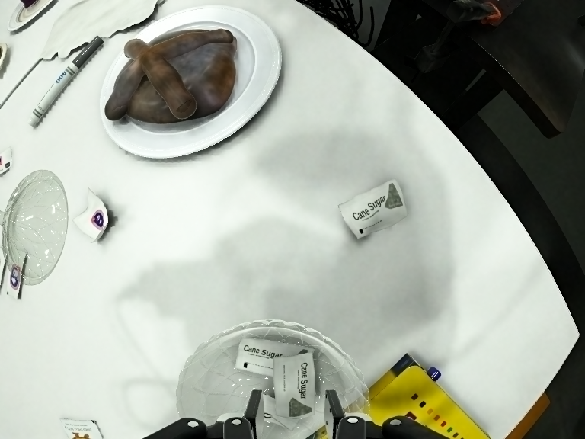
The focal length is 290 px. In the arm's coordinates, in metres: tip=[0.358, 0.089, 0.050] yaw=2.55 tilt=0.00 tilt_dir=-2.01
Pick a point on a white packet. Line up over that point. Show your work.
White packet: pixel (286, 389)
Where the gripper would land: (293, 379)
Error right in the image ≈ -0.006 m
Error up in the image ≈ -0.008 m
Image right, in the arm's axes = (cos(yaw), sin(yaw)) = (cos(2.55), sin(2.55)) = (-0.830, 0.558)
Image up, in the arm's axes = (-sin(yaw), cos(yaw)) = (-0.558, -0.830)
Move = error right * image right + error up * image up = -0.006 * (-0.830, 0.558) + (-0.008) * (-0.558, -0.830) = (0.009, 0.003) m
New position = tip + move = (0.358, 0.089) + (0.009, 0.003) = (0.367, 0.092) m
Length of the move = sqrt(0.009^2 + 0.003^2) = 0.009 m
Lined up before moving (within 0.02 m)? 0.009 < 0.02, so yes
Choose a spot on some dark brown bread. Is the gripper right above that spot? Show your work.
Dark brown bread: pixel (167, 94)
Where the gripper would land: (293, 379)
Error right in the image ≈ -0.100 m
Error up in the image ≈ 0.213 m
Image right, in the arm's axes = (cos(yaw), sin(yaw)) = (cos(2.55), sin(2.55)) = (-0.830, 0.558)
Image up, in the arm's axes = (-sin(yaw), cos(yaw)) = (-0.558, -0.830)
Move = error right * image right + error up * image up = -0.100 * (-0.830, 0.558) + 0.213 * (-0.558, -0.830) = (-0.036, -0.233) m
New position = tip + move = (0.358, 0.089) + (-0.036, -0.233) = (0.322, -0.144) m
Length of the move = sqrt((-0.036)^2 + (-0.233)^2) = 0.236 m
Lined up (within 0.02 m)? 0.236 >= 0.02, so no
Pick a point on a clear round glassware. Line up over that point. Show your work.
Clear round glassware: pixel (45, 224)
Where the gripper would land: (293, 379)
Error right in the image ≈ -0.237 m
Error up in the image ≈ 0.111 m
Image right, in the arm's axes = (cos(yaw), sin(yaw)) = (cos(2.55), sin(2.55)) = (-0.830, 0.558)
Image up, in the arm's axes = (-sin(yaw), cos(yaw)) = (-0.558, -0.830)
Move = error right * image right + error up * image up = -0.237 * (-0.830, 0.558) + 0.111 * (-0.558, -0.830) = (0.135, -0.224) m
New position = tip + move = (0.358, 0.089) + (0.135, -0.224) = (0.493, -0.135) m
Length of the move = sqrt(0.135^2 + (-0.224)^2) = 0.262 m
Lined up before moving (within 0.02 m)? 0.262 >= 0.02, so no
